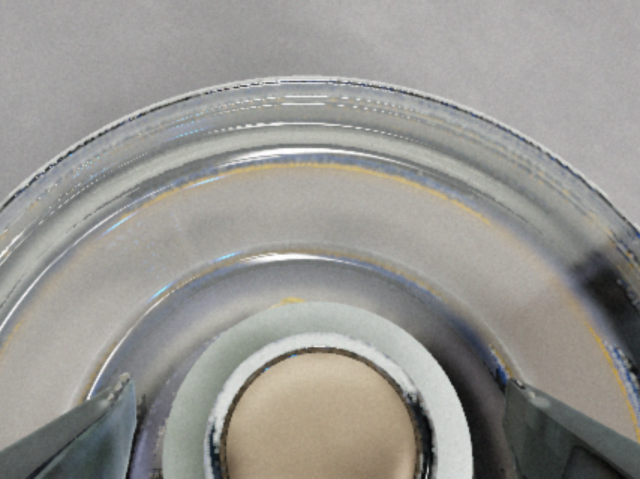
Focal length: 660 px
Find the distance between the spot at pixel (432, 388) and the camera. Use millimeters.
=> That's 156 mm.
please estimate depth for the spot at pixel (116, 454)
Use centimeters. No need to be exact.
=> It's 11 cm away.
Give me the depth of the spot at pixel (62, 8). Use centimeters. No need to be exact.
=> The spot at pixel (62, 8) sits about 40 cm away.
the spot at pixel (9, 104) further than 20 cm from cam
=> Yes
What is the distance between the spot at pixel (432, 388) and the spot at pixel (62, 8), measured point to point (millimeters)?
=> They're about 350 mm apart.
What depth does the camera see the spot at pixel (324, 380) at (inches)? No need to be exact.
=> About 5 in.
